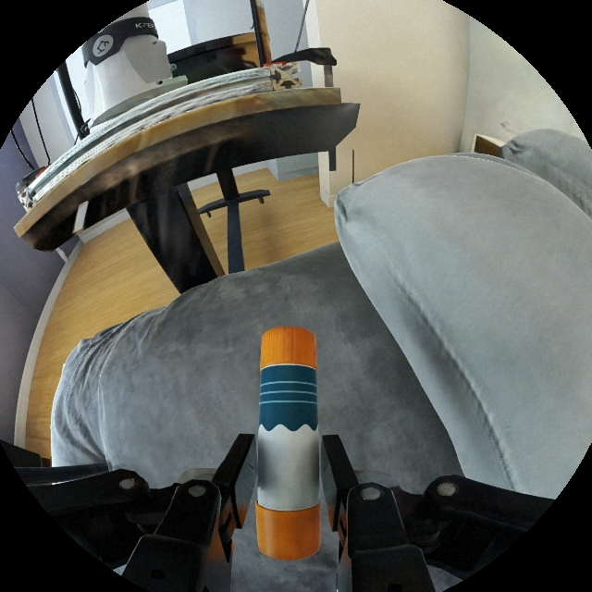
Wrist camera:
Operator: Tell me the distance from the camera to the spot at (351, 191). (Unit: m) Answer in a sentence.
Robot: The photo places the spot at (351, 191) at a depth of 0.180 metres.
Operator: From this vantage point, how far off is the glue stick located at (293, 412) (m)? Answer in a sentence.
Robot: From where the picture was taken, the glue stick located at (293, 412) is about 0.080 metres away.
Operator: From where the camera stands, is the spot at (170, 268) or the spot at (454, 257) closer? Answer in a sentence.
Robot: Of the spot at (170, 268) and the spot at (454, 257), nearest the camera position is the spot at (454, 257).
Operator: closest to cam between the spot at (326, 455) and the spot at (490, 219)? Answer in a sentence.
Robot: Looking at the spot at (326, 455) and the spot at (490, 219), what sits nearer the lens is the spot at (326, 455).
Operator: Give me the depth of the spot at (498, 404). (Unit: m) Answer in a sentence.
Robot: Looking through the camera, the spot at (498, 404) is about 0.083 metres away.
